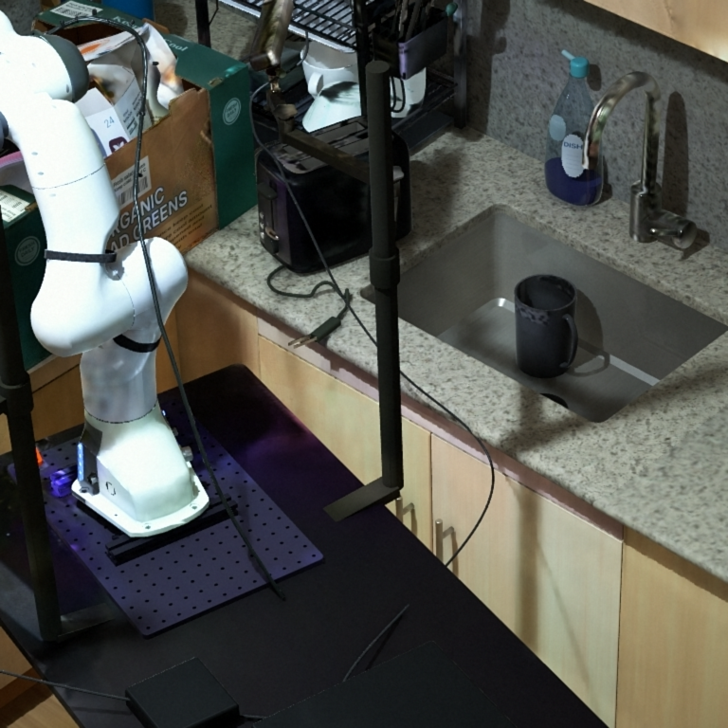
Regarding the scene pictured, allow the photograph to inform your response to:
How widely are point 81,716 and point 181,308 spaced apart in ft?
3.808

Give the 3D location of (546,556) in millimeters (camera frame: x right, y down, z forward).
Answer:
(293, 310, 4316)

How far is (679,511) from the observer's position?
405.3cm

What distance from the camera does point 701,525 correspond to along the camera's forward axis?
4.026 metres

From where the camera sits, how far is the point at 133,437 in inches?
156.99

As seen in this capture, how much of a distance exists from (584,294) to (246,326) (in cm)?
59.1

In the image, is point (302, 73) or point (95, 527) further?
point (302, 73)

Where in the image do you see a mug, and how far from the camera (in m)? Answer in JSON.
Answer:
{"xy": [537, 348], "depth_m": 4.624}

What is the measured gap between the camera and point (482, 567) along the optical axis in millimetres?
4456

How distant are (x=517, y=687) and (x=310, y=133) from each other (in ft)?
3.916

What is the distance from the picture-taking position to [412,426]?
4407mm

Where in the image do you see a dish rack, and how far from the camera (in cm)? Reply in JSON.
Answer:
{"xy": [364, 22], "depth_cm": 451.8}

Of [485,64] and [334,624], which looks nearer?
[334,624]

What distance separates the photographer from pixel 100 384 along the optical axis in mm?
3935

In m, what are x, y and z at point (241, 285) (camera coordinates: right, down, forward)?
(-0.208, -0.132, 4.538)

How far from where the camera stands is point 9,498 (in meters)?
4.125

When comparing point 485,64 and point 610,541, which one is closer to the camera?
point 610,541

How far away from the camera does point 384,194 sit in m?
3.762

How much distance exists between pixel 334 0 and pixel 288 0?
0.620 meters
